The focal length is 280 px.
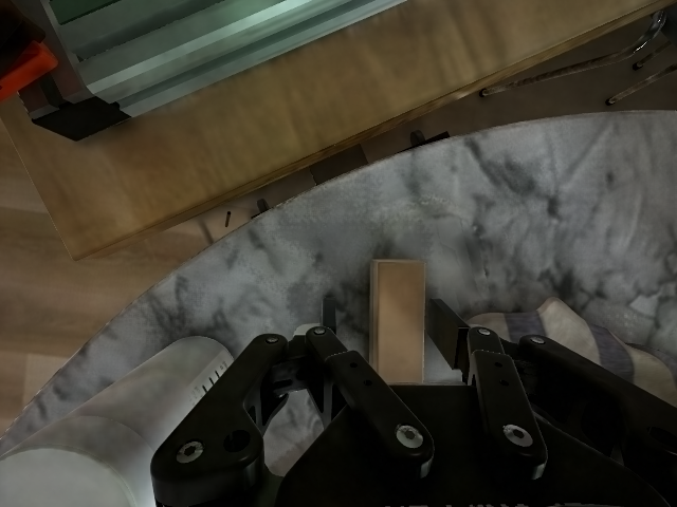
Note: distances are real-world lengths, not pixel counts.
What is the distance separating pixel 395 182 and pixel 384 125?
0.058 meters

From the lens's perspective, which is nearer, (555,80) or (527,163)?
(527,163)

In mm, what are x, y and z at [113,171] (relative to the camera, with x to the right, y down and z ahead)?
(-152, -55, 191)

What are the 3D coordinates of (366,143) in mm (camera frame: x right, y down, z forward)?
(90, -353, 901)

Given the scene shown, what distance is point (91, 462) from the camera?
8.0 cm

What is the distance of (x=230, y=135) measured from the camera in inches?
7.56

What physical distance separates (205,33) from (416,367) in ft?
0.692

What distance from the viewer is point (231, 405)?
7.6 centimetres

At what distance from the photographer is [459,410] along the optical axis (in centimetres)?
7.9

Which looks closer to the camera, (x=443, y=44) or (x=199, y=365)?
(x=199, y=365)

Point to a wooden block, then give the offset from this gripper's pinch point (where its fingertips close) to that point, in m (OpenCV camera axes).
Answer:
[404,341], offset (0.010, 0.012, -0.020)

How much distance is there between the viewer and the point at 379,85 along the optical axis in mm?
193

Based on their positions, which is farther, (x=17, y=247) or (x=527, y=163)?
(x=17, y=247)

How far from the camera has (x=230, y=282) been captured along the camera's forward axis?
0.561 ft

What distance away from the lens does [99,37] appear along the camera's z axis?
151mm

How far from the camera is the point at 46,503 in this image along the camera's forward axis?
0.080 m

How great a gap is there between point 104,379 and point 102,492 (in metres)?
0.119

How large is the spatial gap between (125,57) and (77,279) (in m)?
1.051
